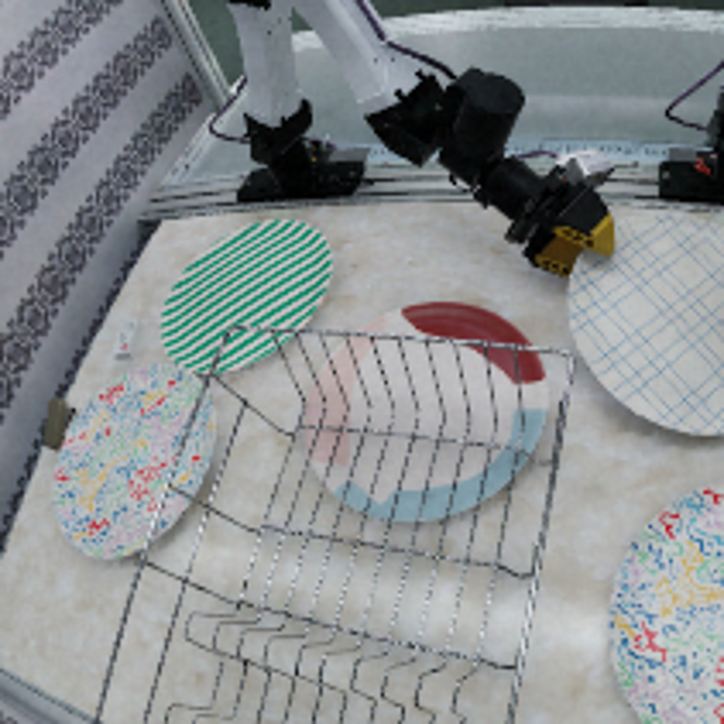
The Euclidean distance from the surface at (132, 554) to the multicolour patterned plate at (701, 636) measures 56.8cm.
In this image, the depth of the multicolour patterned plate at (701, 636) is roughly 41.1cm.
In camera coordinates, the surface at (681, 358) has a depth of 53.7cm.
From the camera's viewpoint, the closer of the surface at (145, 684) and the surface at (461, 701) is the surface at (461, 701).
